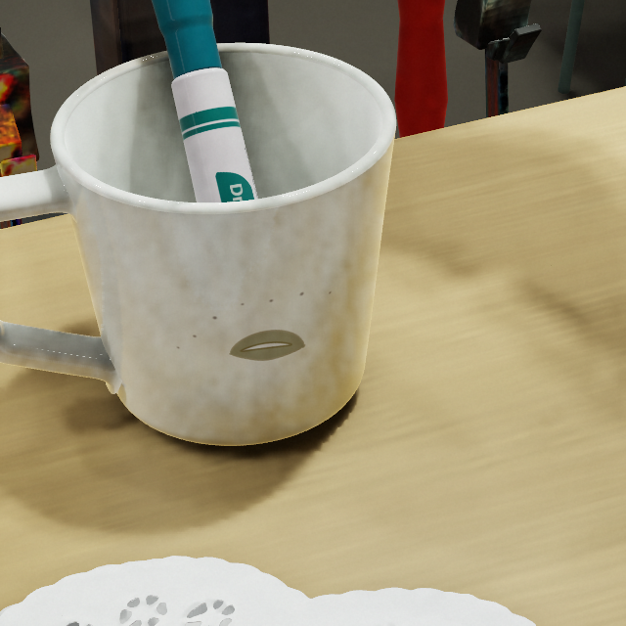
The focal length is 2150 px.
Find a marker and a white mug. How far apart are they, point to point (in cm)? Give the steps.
Marker: pixel (206, 111), depth ≈ 61.2 cm
White mug: pixel (176, 283), depth ≈ 57.2 cm
Gap in the image plane ≈ 5.0 cm
Depth gap = 61.2 - 57.2 = 4.0 cm
Total distance = sqrt(gap in the image plane^2 + depth gap^2) = sqrt(5.0^2 + 4.0^2) = 6.4 cm
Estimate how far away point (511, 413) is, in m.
0.627
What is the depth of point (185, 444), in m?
0.619
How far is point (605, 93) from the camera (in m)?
0.791
